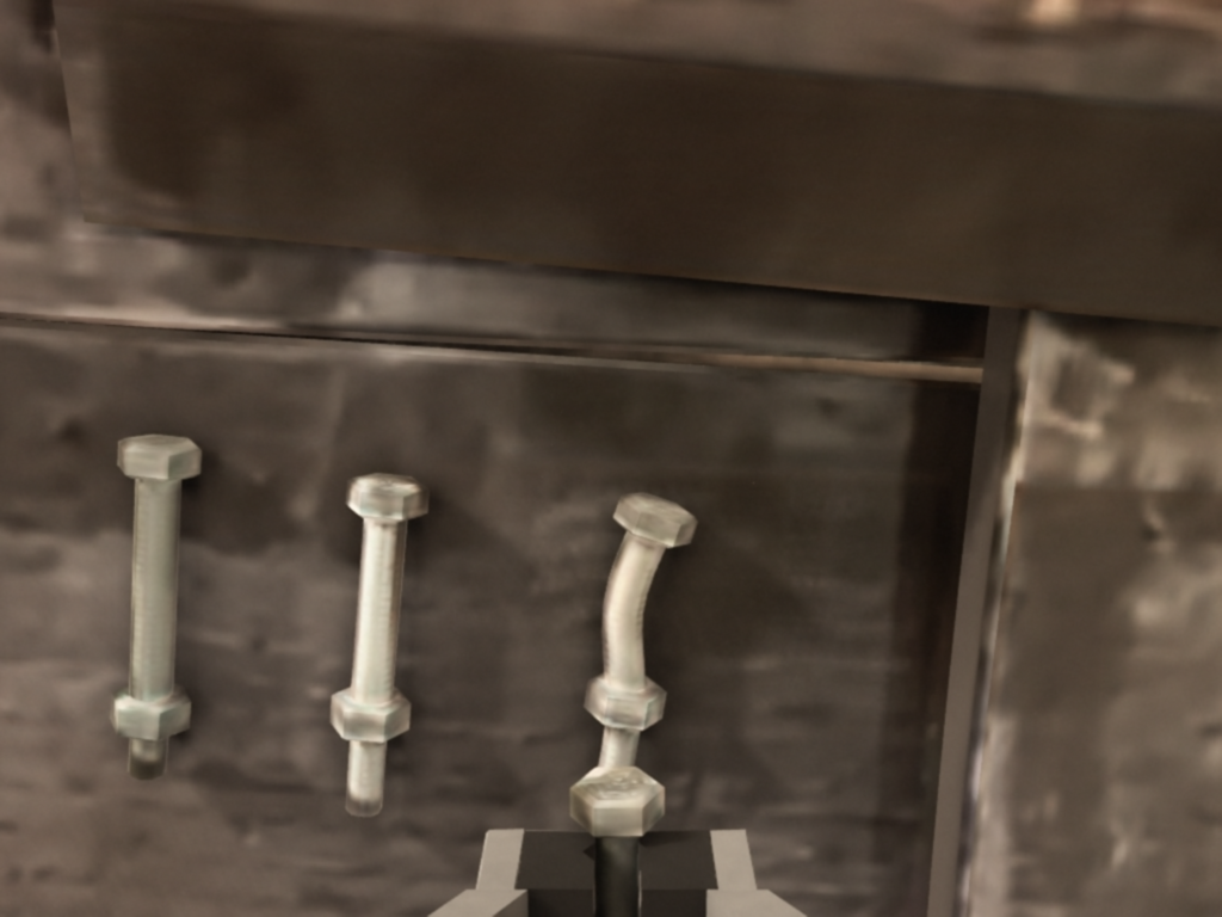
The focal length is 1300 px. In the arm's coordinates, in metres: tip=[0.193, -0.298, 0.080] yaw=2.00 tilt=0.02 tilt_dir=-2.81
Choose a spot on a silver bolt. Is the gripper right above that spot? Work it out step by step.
Silver bolt: at (605, 694)
Where the gripper would land: (614, 723)
Offset right in the picture ≈ -0.002 m
Offset up in the picture ≈ 0.006 m
Picture right, in the arm's axes = (cos(yaw), sin(yaw)) = (cos(2.00), sin(2.00)) = (-0.416, 0.909)
Picture up, in the arm's axes = (-sin(yaw), cos(yaw)) = (-0.909, -0.416)
Move = offset right × picture right + offset up × picture up = -0.002 × (-0.416, 0.909) + 0.006 × (-0.909, -0.416) = (-0.005, -0.004) m
Target = tip + move = (0.193, -0.298) + (-0.005, -0.004) = (0.188, -0.302) m
Distance to move = √((-0.005)² + (-0.004)²) = 0.006 m
Lined up (within 0.02 m)? 0.006 < 0.02, so yes
